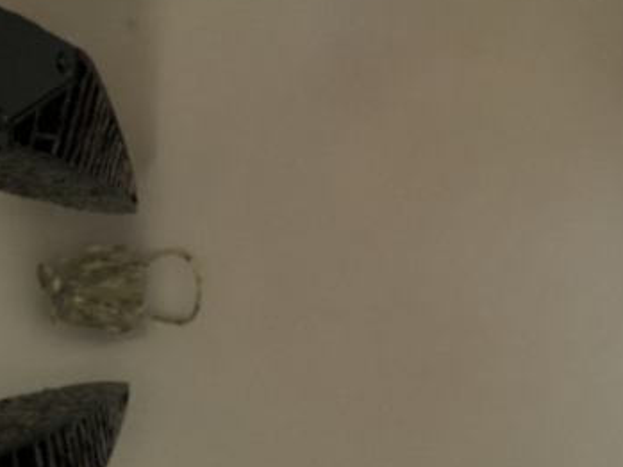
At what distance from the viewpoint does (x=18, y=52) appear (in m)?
0.137

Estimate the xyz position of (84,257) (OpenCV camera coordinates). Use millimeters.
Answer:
(-62, 7, 212)

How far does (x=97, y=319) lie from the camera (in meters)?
0.210

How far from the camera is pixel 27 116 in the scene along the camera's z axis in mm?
142

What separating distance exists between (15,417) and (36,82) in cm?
6.5

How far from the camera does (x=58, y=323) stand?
0.207 metres

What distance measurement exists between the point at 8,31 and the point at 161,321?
0.101m

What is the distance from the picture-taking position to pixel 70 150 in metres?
0.155

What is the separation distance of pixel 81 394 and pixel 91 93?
0.069 metres

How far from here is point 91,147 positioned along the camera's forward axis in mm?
163

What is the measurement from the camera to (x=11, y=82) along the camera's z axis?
5.31 inches

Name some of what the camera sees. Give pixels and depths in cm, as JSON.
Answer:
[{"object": "thin chain necklace", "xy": [111, 311], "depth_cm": 20.8}]

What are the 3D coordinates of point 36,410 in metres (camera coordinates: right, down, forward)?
(-0.056, 0.037, 0.160)

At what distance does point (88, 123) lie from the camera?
162mm

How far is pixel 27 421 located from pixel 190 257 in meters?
0.077
